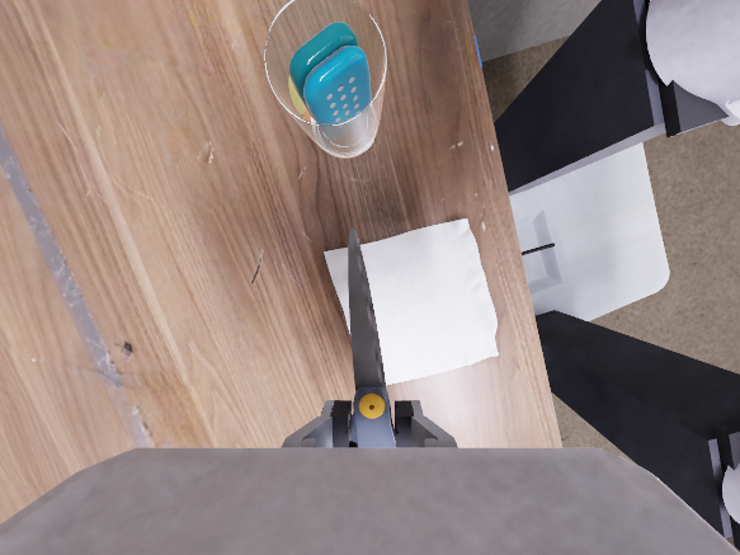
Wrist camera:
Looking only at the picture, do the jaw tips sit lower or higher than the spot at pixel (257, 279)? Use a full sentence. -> The jaw tips are lower in the picture.
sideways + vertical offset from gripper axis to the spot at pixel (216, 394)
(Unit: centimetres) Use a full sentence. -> In the gripper's own frame, pointing the fingers straight at the spot at pixel (216, 394) calls for a shift of 18cm left and 7cm down.
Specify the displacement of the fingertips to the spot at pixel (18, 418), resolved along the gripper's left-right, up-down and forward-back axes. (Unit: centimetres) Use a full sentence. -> The move that takes the tool tip to the spot at pixel (18, 418), in its own frame, is 41cm left, 10cm down and 13cm forward.
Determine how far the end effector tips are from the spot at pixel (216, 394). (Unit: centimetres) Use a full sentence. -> Distance from the claw tips to the spot at pixel (216, 394) is estimated at 23cm.
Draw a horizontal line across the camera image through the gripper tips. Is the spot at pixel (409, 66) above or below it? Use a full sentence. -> The spot at pixel (409, 66) appears above the gripper tips in the camera image.
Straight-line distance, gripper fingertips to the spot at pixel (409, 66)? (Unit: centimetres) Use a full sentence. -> The distance from the fingertips to the spot at pixel (409, 66) is 30cm.
